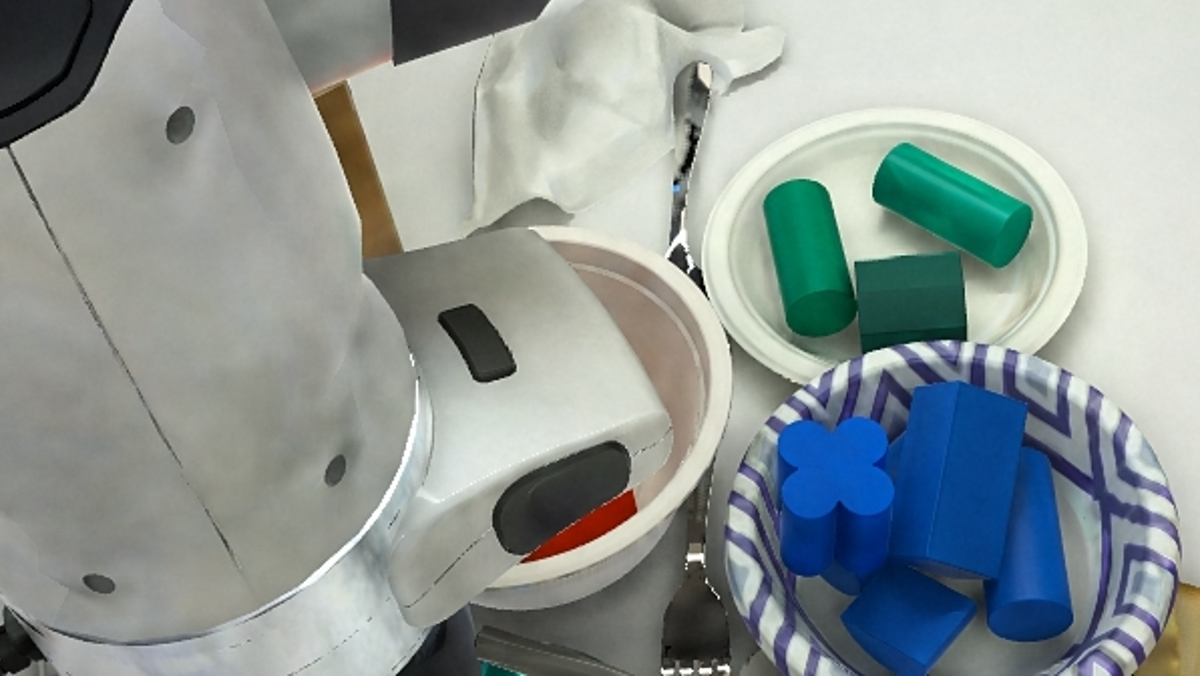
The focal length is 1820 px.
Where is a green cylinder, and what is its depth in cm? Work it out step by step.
Pixel: (831, 290)
Opposite edges: (788, 181), (827, 335)
Size in pixels = sqrt((827 - 788)^2 + (335 - 181)^2) = 159 px
True size ≈ 6.5 cm
Distance from the camera = focal length * true size / size in pixels = 1820 * 6.5 / 159 = 74.4 cm
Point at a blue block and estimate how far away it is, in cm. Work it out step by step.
Pixel: (935, 469)
Opposite edges: (939, 575), (972, 384)
Size in pixels = sqrt((972 - 939)^2 + (575 - 384)^2) = 194 px
True size ≈ 6.5 cm
Distance from the camera = focal length * true size / size in pixels = 1820 * 6.5 / 194 = 61.0 cm
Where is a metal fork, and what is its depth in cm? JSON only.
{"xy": [696, 626], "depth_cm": 62.8}
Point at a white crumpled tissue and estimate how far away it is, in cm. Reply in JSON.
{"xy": [620, 43], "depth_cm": 81.3}
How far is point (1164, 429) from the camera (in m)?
0.669
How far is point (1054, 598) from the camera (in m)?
0.594
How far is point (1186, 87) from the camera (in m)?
0.792
